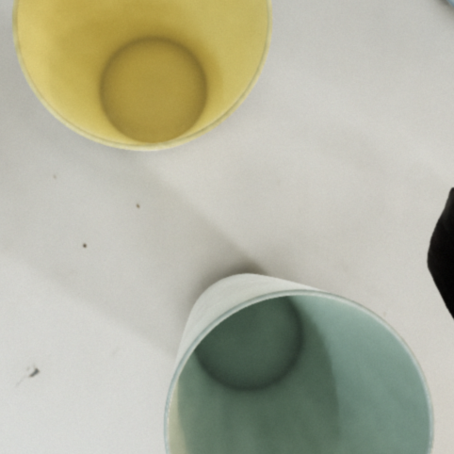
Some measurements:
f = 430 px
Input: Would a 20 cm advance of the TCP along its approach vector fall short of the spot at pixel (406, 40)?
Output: No.
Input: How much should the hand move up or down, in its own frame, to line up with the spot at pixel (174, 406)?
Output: Down: 7.3 cm.
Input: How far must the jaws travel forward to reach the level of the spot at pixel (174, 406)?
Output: 1.0 cm.
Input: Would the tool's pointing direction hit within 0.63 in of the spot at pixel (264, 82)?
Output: No.
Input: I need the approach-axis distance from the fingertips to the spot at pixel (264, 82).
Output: 12.8 cm.
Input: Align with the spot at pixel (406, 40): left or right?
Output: Right.
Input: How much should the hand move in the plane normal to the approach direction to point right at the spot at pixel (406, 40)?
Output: Right: 10.7 cm / up: 2.0 cm.
